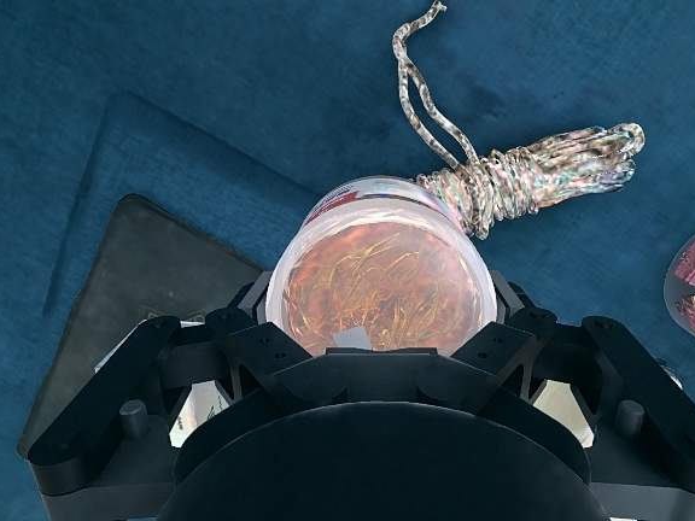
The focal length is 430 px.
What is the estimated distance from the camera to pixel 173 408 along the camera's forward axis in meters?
0.127

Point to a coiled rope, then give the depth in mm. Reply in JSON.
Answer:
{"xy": [471, 197], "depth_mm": 248}

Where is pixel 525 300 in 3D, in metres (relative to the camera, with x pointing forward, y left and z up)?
(0.151, -0.065, -0.015)

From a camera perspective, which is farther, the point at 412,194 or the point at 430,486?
the point at 412,194

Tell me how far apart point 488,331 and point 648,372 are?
40 mm

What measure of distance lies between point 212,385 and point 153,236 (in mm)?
114

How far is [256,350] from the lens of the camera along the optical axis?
0.354 ft

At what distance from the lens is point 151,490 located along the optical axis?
0.088 metres

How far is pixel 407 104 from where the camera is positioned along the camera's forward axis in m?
0.228

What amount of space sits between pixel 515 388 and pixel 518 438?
64 mm

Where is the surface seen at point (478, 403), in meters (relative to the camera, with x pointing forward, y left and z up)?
(0.089, -0.028, -0.030)

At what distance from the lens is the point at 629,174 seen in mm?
231

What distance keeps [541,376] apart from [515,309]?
2.2 cm

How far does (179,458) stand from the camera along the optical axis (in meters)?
0.087

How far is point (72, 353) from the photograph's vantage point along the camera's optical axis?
35.3 cm

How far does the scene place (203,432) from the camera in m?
0.090

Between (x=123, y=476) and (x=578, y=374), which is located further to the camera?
(x=578, y=374)

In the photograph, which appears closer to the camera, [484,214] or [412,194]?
[412,194]
